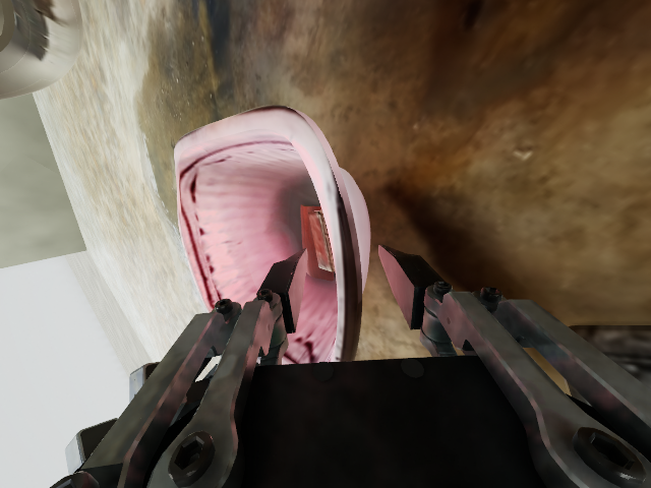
> Tell which is farther away: the surface at column 424, row 477 or the surface at column 252, row 291.
the surface at column 252, row 291
> Find the real distance, not the image one, between the surface at column 424, row 477 and the surface at column 541, row 446. [cm]
1.6 centimetres
> I'd like to know the distance between the surface at column 451, row 373 and the surface at column 424, row 446. [cm]
1.5 centimetres
> Looking at this photo, is the surface at column 451, row 373 or the surface at column 327, row 147 farther from where the picture was taken?
the surface at column 327, row 147
> How far into the scene is the surface at column 310, row 442, counting from the camera? [cm]
3.4 centimetres
> Say the depth of the surface at column 541, row 446. [cm]
2.8 centimetres
> please estimate depth for the surface at column 424, row 446
[cm]
3.2 centimetres
> Please determine how far apart the surface at column 252, row 291 and the surface at column 327, row 147 are. [cm]
22.8 centimetres
